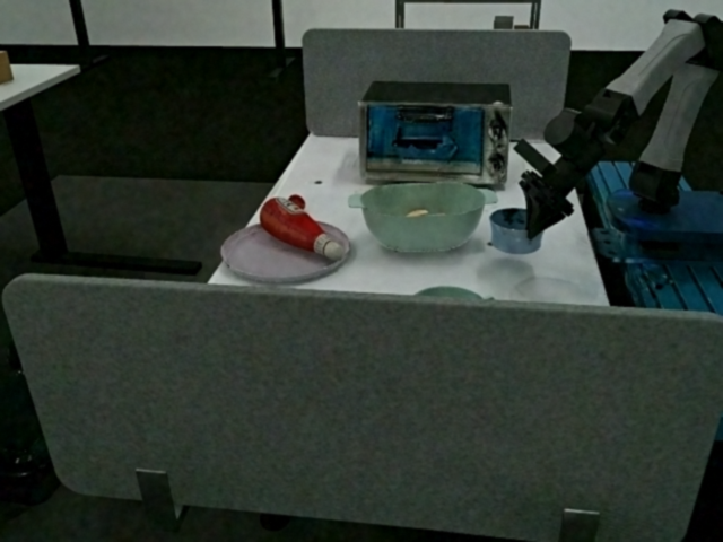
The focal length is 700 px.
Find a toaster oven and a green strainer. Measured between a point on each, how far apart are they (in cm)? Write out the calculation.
Toaster oven: pixel (456, 124), depth ≈ 170.3 cm
Green strainer: pixel (394, 227), depth ≈ 139.9 cm
Gap in the image plane ≈ 31.7 cm
Depth gap = 170.3 - 139.9 = 30.4 cm
Distance = √(gap in the image plane² + depth gap²) = √(31.7² + 30.4²) = 43.9 cm
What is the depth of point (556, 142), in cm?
117.5
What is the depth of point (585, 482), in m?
0.765
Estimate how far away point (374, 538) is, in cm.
153.4
